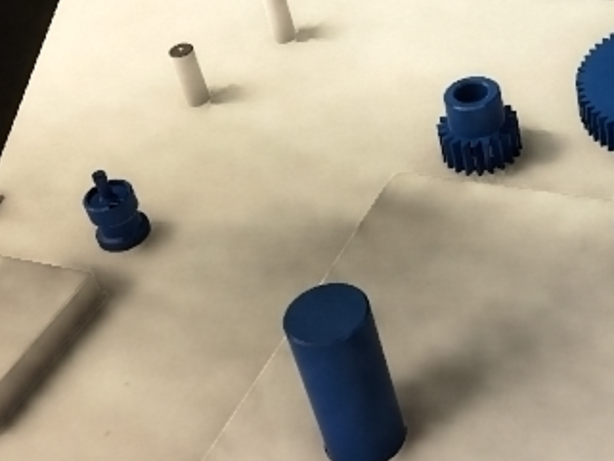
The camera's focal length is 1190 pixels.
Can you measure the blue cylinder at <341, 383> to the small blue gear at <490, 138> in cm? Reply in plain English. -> The segment joining the blue cylinder at <341, 383> and the small blue gear at <490, 138> has a length of 11.5 centimeters.
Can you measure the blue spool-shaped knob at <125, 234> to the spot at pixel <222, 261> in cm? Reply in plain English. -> The segment joining the blue spool-shaped knob at <125, 234> and the spot at pixel <222, 261> has a length of 3.0 centimeters.
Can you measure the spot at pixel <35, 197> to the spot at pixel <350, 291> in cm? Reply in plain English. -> The segment joining the spot at pixel <35, 197> and the spot at pixel <350, 291> has a length of 16.4 centimeters.
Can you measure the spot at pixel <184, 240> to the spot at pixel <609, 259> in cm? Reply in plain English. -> The segment joining the spot at pixel <184, 240> and the spot at pixel <609, 259> has a length of 12.0 centimeters.
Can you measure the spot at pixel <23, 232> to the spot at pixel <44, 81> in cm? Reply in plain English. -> The segment joining the spot at pixel <23, 232> and the spot at pixel <44, 81> has a length of 8.2 centimeters.
